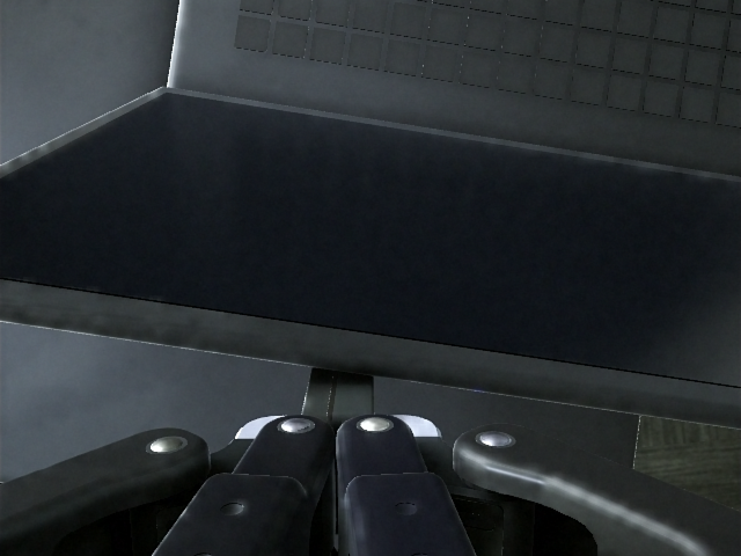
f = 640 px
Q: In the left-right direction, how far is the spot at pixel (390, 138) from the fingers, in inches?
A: right by 0.6 inches
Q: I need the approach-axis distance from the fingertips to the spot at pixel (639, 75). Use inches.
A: 7.7 inches
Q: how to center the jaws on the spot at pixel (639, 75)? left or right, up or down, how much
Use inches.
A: right by 5.6 inches / up by 3.7 inches
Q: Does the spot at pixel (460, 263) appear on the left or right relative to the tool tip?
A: right
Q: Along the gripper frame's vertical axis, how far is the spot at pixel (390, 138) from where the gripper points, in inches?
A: up by 2.4 inches
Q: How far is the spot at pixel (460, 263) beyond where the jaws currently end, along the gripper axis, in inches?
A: 1.0 inches
